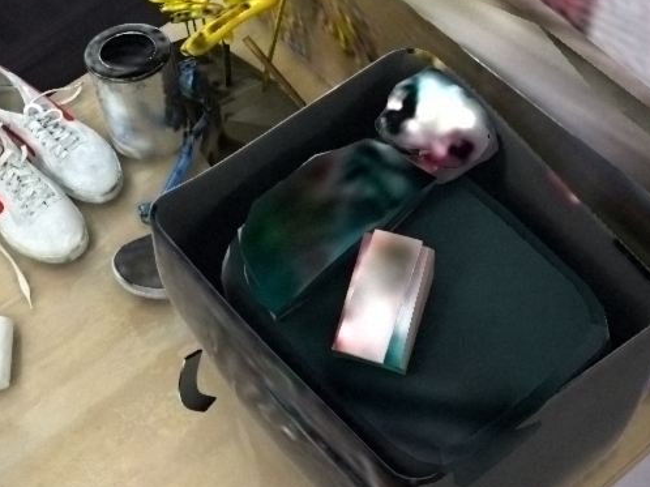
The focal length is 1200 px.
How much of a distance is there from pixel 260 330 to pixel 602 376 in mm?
296

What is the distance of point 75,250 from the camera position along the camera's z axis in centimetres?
137.6

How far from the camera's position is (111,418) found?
4.245 feet

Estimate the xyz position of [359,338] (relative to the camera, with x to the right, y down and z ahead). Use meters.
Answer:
(0.028, 0.077, 0.976)

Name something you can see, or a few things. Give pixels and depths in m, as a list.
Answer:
- black ring (114, 63): 1.350 m
- small pinkish white block (383, 294): 0.983 m
- blue strip (187, 140): 1.436 m
- large dark grey bin (422, 475): 0.984 m
- red striped white shoe (21, 213): 1.391 m

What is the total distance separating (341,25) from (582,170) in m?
0.377

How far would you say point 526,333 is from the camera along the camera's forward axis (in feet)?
3.346

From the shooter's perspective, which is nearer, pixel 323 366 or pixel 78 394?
pixel 323 366

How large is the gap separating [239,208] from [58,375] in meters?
0.312

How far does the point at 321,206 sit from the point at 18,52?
5.999ft

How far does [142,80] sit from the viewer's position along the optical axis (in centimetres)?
134.2

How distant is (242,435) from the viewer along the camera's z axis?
1.278m

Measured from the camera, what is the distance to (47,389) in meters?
1.315

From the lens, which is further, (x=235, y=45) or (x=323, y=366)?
(x=235, y=45)

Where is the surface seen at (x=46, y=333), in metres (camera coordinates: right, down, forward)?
(-0.317, 0.102, 1.351)

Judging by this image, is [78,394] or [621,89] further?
[78,394]

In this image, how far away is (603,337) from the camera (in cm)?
101.5

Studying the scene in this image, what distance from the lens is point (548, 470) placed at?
110.3 cm
